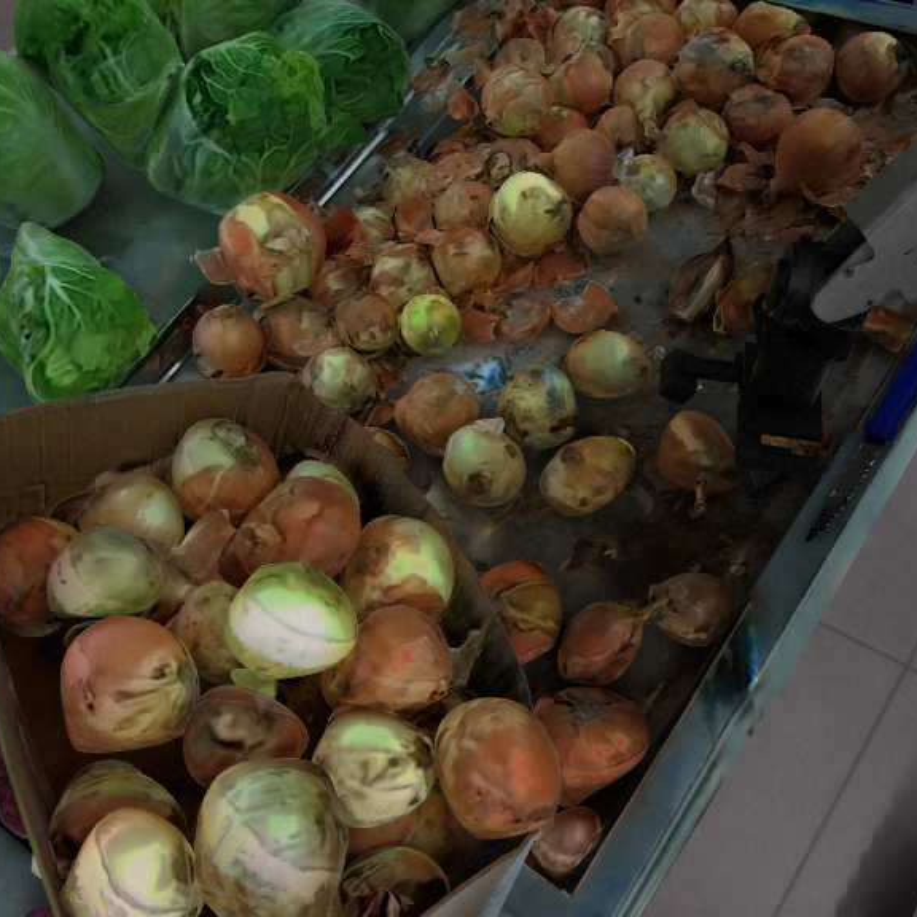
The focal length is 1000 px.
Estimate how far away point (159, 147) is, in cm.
127.2
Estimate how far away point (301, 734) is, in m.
0.72
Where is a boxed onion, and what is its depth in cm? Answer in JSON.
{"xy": [357, 761], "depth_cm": 67.8}
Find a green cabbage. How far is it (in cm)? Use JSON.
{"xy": [77, 317], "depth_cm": 116.6}
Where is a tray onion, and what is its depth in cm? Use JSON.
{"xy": [616, 631], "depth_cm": 94.1}
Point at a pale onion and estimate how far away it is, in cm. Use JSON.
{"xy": [284, 628], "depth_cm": 68.4}
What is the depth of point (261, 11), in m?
1.44
